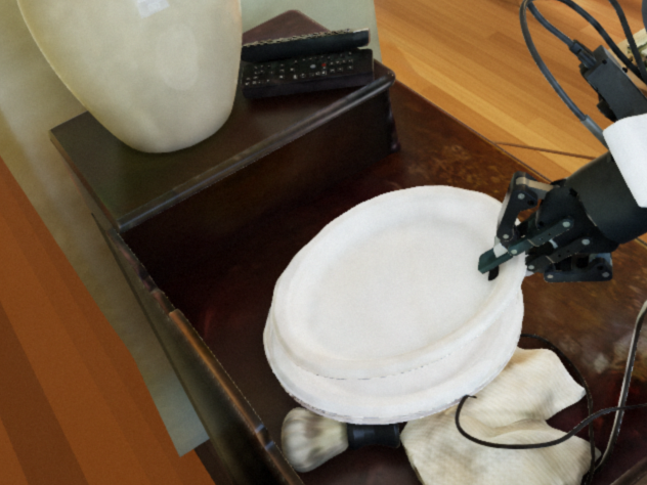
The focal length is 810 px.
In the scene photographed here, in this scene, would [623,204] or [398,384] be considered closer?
[623,204]

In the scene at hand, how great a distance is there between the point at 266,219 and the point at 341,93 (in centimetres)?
17.6

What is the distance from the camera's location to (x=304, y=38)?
3.206 feet

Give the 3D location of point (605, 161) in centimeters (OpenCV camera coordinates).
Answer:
(22.3, -6.4, 64.1)

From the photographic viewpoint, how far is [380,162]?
104.0 cm

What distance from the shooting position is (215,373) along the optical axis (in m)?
0.645

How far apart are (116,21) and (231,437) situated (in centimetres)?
56.0

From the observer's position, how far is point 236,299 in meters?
0.916

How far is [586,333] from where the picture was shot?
80.1 cm

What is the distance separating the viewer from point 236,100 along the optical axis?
980 millimetres

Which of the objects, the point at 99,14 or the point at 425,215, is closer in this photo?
the point at 99,14

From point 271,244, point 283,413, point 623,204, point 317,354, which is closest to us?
point 623,204

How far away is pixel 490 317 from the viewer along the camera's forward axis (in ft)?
2.248

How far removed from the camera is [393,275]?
0.801m

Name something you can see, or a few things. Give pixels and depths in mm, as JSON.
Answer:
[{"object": "black cord", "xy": [613, 438], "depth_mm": 687}, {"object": "white plate", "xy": [389, 268], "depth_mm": 812}, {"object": "black remote control", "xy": [258, 50], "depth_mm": 981}, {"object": "shaving brush", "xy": [317, 433], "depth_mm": 731}]

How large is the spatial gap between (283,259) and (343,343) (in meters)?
0.215

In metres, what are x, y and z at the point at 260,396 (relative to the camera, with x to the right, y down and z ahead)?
(-0.064, 0.155, 0.816)

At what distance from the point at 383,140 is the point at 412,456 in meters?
0.454
